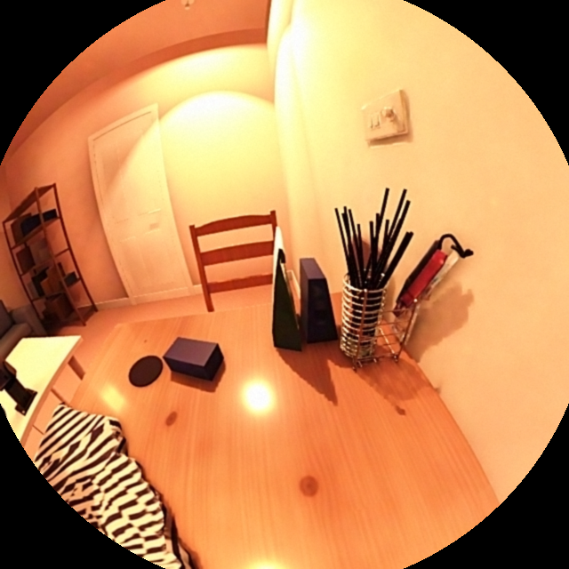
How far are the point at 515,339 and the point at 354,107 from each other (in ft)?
1.754

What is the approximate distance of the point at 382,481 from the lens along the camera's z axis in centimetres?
16.7

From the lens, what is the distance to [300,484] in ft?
0.608

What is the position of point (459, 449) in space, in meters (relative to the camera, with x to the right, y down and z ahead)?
(0.252, 0.238, 0.164)

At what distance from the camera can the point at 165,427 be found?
0.260 m

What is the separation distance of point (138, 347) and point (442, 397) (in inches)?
26.29

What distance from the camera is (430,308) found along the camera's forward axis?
288 millimetres

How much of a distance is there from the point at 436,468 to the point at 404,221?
39.6 cm

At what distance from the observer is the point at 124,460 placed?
181 mm

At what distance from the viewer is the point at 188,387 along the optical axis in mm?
339

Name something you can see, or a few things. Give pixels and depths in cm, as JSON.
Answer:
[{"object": "red packet", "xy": [435, 259], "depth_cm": 23.7}, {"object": "small dark blue box", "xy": [197, 357], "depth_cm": 34.9}, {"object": "chair", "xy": [236, 249], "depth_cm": 95.8}, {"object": "coaster", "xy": [150, 367], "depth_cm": 37.6}]

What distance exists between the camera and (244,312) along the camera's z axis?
0.541m

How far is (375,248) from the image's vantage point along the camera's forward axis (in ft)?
0.939

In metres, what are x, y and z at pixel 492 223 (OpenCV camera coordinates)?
(0.230, -0.068, 0.148)

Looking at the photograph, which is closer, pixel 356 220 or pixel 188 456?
pixel 188 456

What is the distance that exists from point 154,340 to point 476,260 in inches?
25.82

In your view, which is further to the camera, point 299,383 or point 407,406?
point 299,383

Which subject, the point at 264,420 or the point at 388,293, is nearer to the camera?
the point at 264,420
